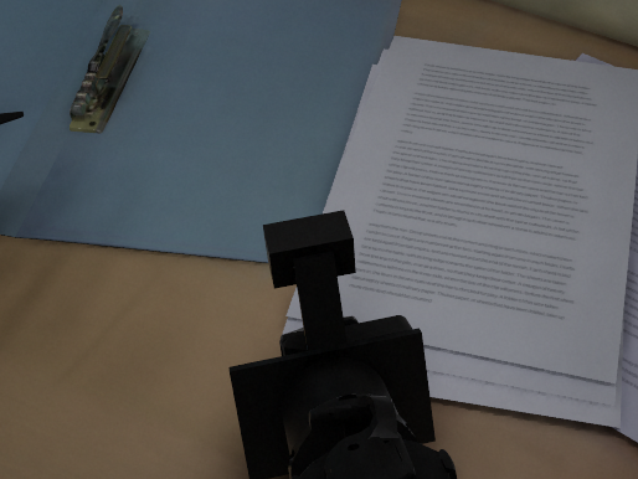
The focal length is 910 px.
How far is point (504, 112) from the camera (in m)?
0.711
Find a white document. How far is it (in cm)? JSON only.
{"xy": [546, 401], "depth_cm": 55.2}
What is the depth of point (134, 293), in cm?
61.6
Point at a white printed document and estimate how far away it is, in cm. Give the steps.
Location: (484, 168)
Opposite edges: (334, 185), (631, 227)
Size in the image = sqrt((631 - 334)^2 + (227 - 185)^2) = 300 px
Real size: about 21.0 cm
Depth = focal length * real size / size in the image = 910 * 21.0 / 300 = 63.7 cm
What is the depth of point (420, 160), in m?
0.674
